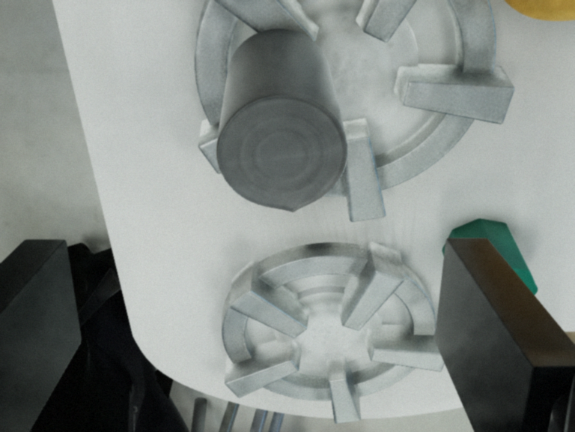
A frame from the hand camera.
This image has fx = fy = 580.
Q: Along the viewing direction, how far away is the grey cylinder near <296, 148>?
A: In this image, the depth of the grey cylinder near <296, 148> is roughly 0.191 meters.
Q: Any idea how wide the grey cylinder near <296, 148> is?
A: The width of the grey cylinder near <296, 148> is 0.041 meters.
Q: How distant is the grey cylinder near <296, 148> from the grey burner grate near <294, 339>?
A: Taking depth into account, the grey burner grate near <294, 339> and the grey cylinder near <296, 148> are 0.200 meters apart.
